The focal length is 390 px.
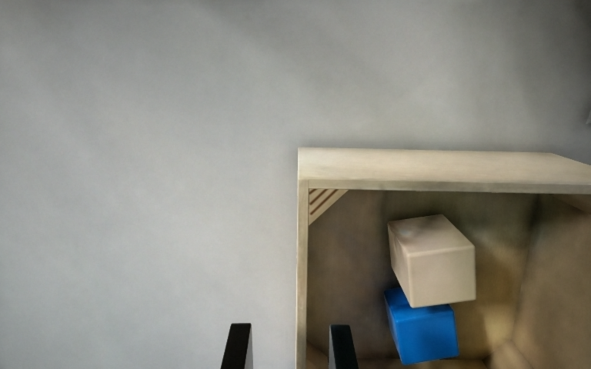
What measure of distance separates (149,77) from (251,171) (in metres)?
0.068

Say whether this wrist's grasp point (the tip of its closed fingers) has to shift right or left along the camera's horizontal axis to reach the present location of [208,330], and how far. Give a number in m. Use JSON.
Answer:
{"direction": "left", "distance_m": 0.051}

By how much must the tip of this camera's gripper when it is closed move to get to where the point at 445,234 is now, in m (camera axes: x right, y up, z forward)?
(0.072, 0.035, 0.042)

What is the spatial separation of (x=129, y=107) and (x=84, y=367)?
0.167 m

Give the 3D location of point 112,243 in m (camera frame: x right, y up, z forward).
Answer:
(-0.103, -0.033, 0.216)

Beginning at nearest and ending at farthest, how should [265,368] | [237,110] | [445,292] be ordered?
1. [445,292]
2. [237,110]
3. [265,368]

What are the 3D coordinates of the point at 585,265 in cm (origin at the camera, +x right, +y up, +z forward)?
(12.8, -3.6, 17.0)

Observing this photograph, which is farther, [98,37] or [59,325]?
[59,325]

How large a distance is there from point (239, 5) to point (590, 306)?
207mm

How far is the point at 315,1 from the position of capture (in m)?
0.181

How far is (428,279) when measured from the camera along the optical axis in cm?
17.2

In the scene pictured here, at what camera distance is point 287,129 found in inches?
7.79

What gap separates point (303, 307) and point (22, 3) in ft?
0.627

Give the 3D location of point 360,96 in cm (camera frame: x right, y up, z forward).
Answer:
(3.3, 4.4, 19.3)

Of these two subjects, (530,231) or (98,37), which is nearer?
(98,37)

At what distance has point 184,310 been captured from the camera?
0.228 meters

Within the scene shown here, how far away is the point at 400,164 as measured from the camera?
16.6 cm

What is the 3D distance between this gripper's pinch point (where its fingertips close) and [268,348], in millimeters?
106

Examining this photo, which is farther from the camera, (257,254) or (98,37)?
(257,254)

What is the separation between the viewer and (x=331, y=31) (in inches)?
7.27

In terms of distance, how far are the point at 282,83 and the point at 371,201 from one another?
0.077m

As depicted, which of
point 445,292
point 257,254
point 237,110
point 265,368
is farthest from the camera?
point 265,368

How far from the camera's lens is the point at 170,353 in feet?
0.778

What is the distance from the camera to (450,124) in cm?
19.7

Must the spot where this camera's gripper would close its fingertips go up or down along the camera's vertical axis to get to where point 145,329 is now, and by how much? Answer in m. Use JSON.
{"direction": "down", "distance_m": 0.029}

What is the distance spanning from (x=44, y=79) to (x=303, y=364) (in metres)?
0.184

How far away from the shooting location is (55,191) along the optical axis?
0.683ft
